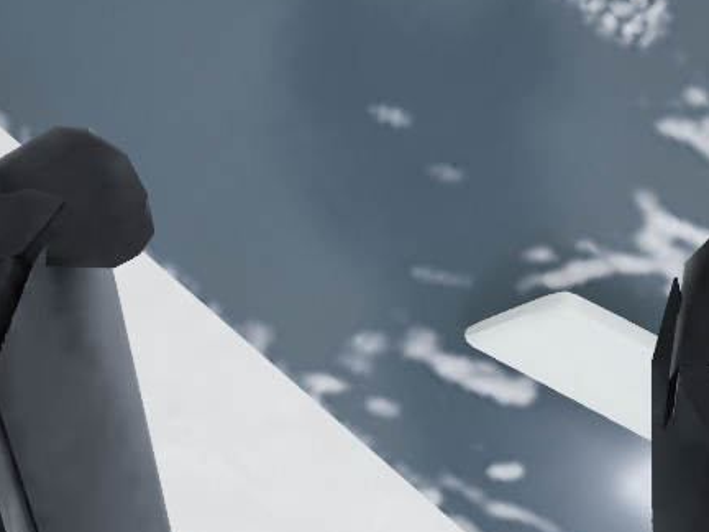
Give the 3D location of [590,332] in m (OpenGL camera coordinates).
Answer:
(0.047, -0.013, -0.276)

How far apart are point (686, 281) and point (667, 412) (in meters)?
0.01

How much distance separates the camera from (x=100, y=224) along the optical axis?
3.83 inches

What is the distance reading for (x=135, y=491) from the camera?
0.389 ft

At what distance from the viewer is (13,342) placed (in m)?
0.09

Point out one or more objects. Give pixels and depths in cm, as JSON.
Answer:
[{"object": "squeegee", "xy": [562, 345], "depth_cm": 28.2}]

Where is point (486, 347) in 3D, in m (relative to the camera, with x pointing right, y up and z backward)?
(0.028, -0.017, -0.290)

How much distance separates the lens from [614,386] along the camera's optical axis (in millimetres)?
286

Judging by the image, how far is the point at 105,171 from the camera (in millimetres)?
102

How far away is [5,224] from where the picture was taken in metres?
0.10

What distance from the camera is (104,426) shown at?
0.360ft

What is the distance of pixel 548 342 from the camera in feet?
0.93

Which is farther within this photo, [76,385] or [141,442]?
[141,442]

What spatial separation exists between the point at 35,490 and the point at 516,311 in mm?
194

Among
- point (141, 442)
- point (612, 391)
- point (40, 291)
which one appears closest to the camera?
point (40, 291)

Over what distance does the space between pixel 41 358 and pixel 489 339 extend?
0.649ft
